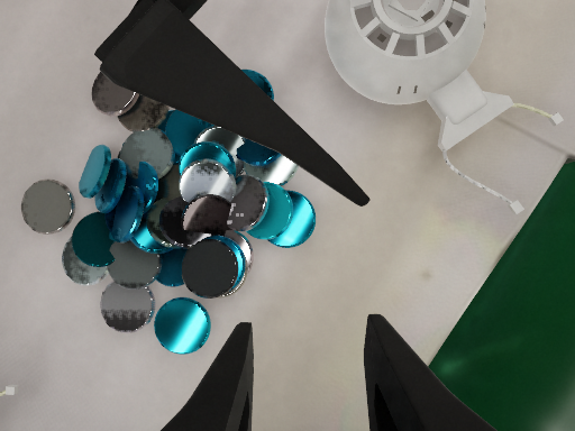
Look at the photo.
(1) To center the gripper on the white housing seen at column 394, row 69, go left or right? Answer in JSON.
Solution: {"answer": "right"}
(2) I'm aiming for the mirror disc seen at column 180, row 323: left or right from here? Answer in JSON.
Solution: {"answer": "left"}
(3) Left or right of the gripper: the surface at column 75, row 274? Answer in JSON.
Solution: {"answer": "left"}
